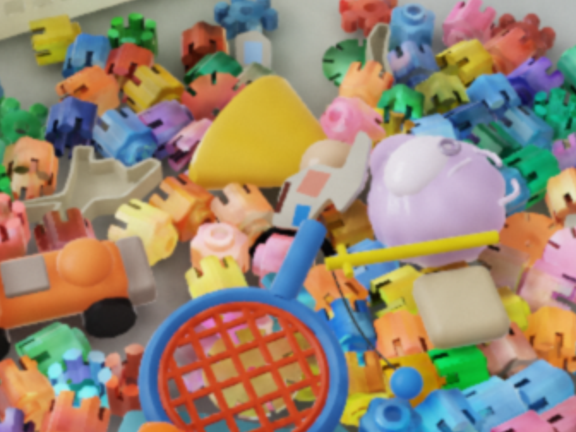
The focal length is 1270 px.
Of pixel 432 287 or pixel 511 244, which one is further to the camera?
pixel 511 244

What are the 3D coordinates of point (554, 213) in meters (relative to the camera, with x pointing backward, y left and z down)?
(-0.443, -0.094, -0.001)

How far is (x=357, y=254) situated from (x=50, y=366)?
0.100 meters

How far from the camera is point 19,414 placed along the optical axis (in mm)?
373

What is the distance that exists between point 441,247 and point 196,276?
8.0 cm

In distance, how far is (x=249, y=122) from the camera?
0.440 m

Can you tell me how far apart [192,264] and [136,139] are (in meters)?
0.057

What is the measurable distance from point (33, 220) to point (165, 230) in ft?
0.167

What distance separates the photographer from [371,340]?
1.297 feet

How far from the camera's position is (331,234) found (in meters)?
0.424

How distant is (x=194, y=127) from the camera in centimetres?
45.4

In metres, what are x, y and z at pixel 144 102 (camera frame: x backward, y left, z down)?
(-0.470, 0.053, -0.042)

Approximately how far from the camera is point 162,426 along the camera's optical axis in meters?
0.348

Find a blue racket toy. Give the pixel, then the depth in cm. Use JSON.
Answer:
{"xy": [330, 405], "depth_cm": 36.9}

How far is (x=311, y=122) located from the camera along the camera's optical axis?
45.1cm

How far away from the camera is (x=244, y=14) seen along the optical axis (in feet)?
1.710
